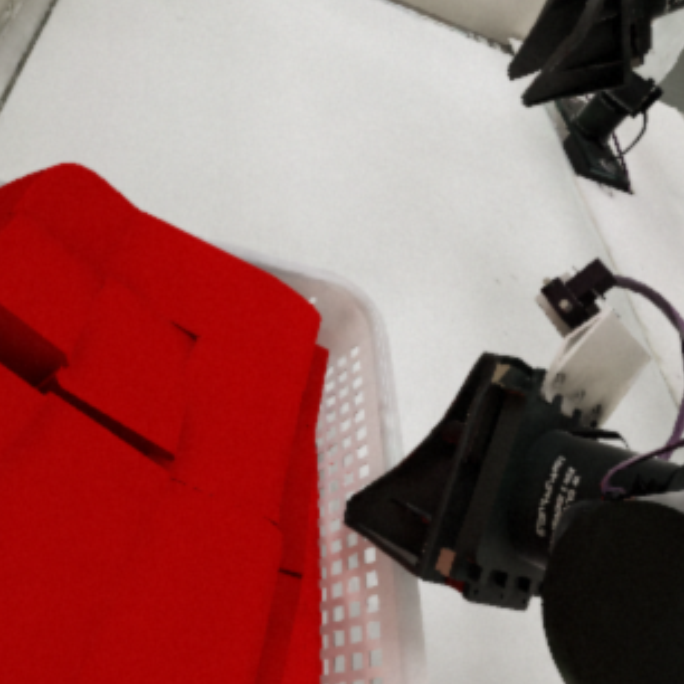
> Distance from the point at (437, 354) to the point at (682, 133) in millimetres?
Estimated: 977 mm.
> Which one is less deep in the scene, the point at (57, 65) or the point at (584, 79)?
Going with the point at (584, 79).
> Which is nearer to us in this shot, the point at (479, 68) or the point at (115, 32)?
the point at (115, 32)
